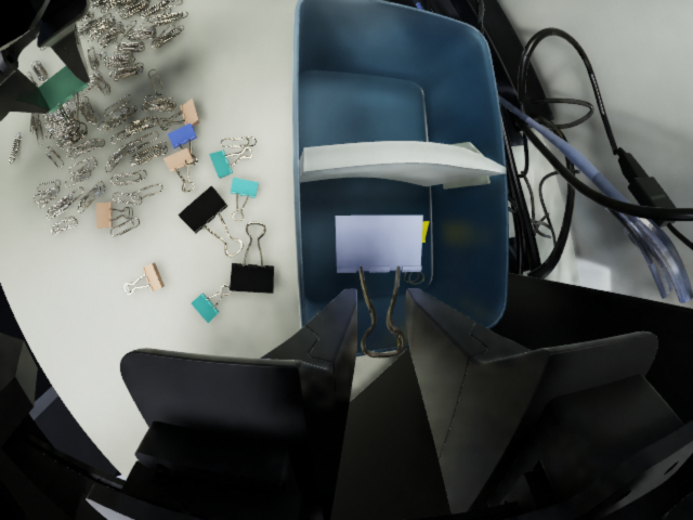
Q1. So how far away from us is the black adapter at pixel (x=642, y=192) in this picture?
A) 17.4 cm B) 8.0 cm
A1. A

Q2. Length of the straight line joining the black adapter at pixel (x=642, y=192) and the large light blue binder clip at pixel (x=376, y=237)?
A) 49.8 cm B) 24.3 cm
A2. B

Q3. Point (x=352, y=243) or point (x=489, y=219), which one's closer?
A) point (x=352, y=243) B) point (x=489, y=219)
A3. A

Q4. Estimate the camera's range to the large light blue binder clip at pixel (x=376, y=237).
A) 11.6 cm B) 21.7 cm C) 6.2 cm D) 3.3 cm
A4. A

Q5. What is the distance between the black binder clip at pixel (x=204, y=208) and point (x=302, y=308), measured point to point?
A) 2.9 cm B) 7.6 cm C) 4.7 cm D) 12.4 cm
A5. D

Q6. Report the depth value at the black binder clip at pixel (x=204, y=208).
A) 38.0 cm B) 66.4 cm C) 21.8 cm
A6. C

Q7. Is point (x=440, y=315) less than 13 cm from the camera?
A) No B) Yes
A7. B

